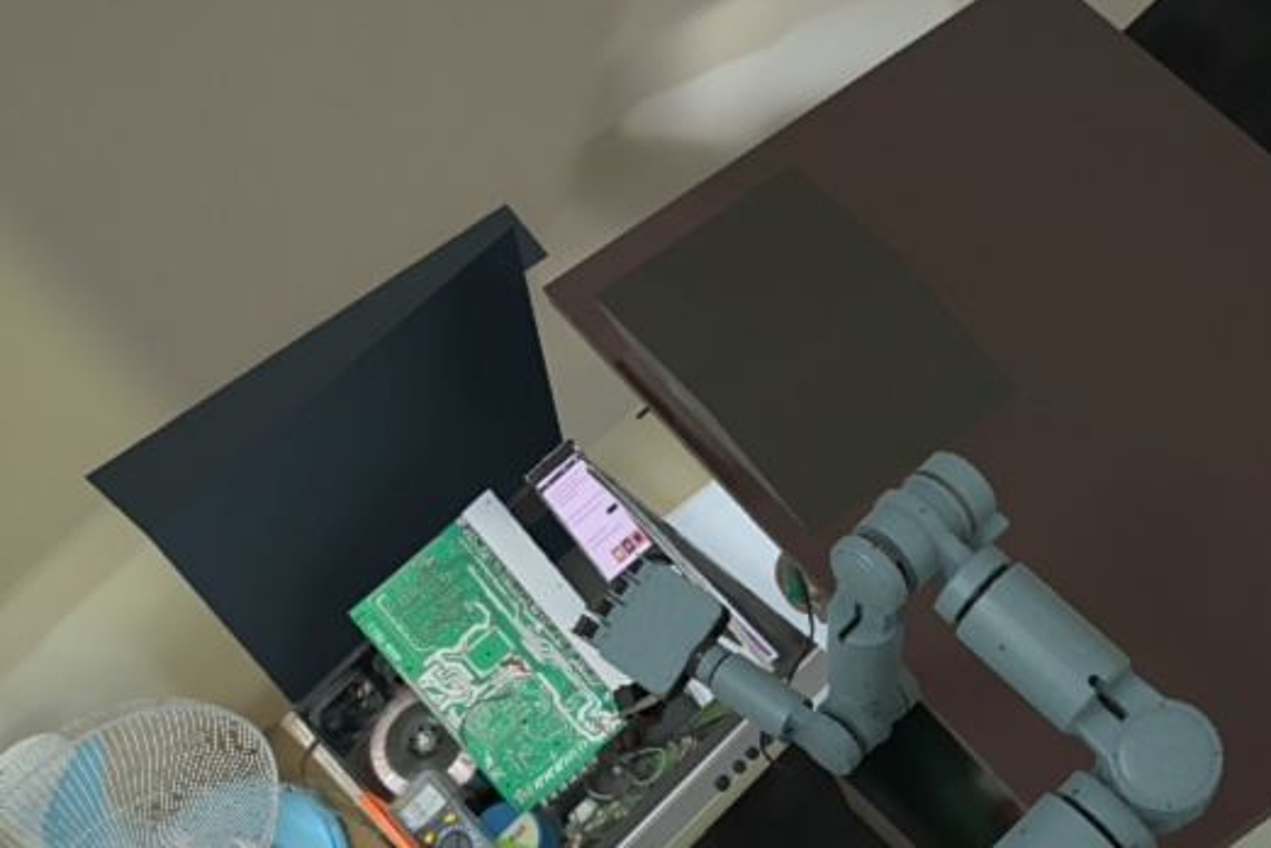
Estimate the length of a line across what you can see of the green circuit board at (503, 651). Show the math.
Actual span ≈ 30.4 cm
Endpoints: (418, 551), (599, 764)
Apparent span = √((599 − 418)² + (764 − 551)²) = 280 px
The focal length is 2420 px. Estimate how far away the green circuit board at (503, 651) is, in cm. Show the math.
Depth = focal length × actual span ÷ apparent span = 2420 × 30.4 ÷ 280 = 262.7 cm
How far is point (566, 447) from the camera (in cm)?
270.0
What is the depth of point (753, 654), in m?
2.62
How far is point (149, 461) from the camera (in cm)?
261.0
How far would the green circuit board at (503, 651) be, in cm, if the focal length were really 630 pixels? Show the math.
Depth = focal length × actual span ÷ apparent span = 630 × 30.4 ÷ 280 = 68.4 cm
